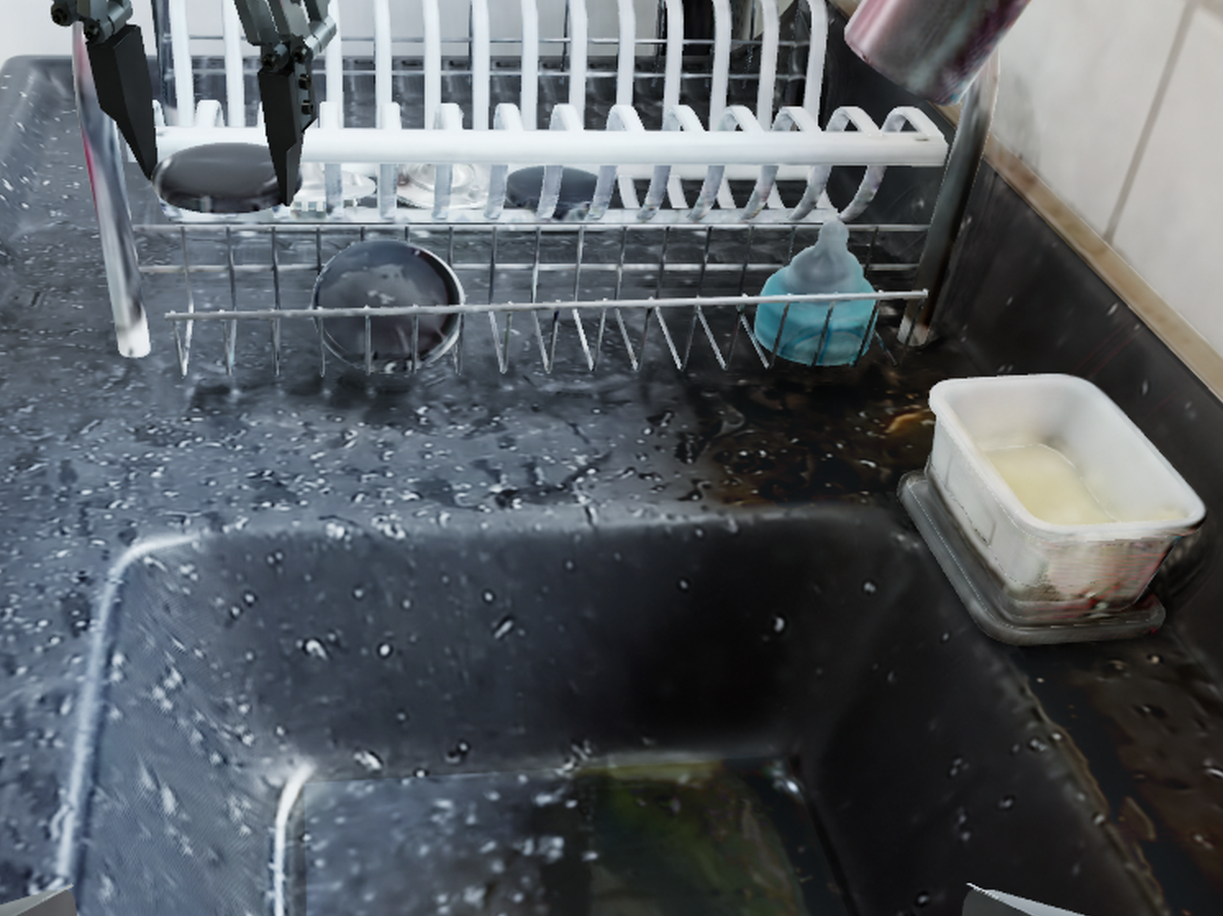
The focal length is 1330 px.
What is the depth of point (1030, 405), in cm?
59.5
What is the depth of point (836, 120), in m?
0.696
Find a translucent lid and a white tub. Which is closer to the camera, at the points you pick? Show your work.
Translucent lid: at (1133, 621), depth ≈ 54.0 cm
White tub: at (1061, 444), depth ≈ 60.2 cm
Comparison: 54.0 < 60.2
Closer to the camera: translucent lid
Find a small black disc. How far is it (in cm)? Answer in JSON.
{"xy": [238, 184], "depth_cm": 53.3}
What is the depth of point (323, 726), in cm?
60.8
